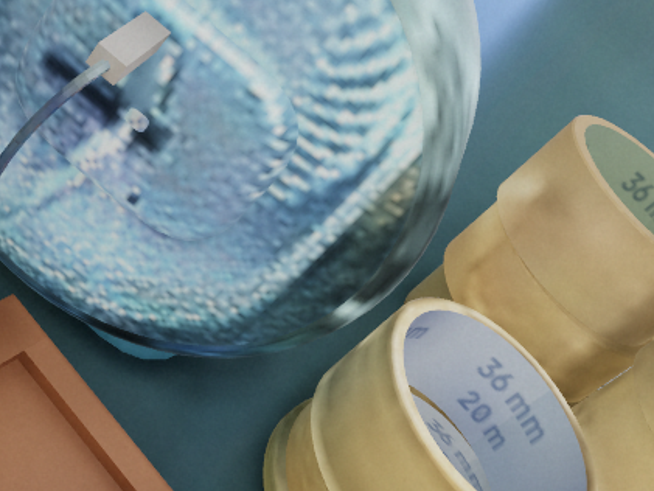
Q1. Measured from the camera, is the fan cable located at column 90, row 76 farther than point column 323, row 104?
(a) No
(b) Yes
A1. (a)

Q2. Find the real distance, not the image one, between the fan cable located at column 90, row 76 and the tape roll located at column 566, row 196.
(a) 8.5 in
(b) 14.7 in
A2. (a)

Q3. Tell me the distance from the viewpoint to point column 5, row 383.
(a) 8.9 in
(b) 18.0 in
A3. (a)

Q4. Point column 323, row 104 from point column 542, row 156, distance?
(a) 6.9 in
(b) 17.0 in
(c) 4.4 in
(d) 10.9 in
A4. (a)

